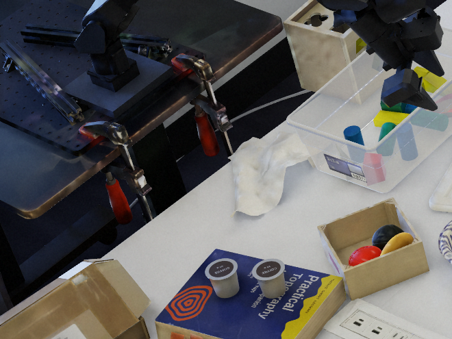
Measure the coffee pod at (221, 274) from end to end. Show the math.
True size ~ 6.1 cm
Edge pixels: (220, 258), (223, 297)
Apparent size = sqrt((223 - 220)**2 + (297 - 258)**2) = 39 px
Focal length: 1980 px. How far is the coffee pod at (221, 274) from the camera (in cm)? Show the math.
Depth = focal length * true size / apparent size = 1980 * 6.1 / 39 = 309.7 cm
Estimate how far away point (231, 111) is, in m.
4.86
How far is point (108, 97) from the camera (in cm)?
333.7
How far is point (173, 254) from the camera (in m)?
3.26
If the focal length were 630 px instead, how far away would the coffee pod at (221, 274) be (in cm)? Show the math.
Depth = focal length * true size / apparent size = 630 * 6.1 / 39 = 98.5 cm
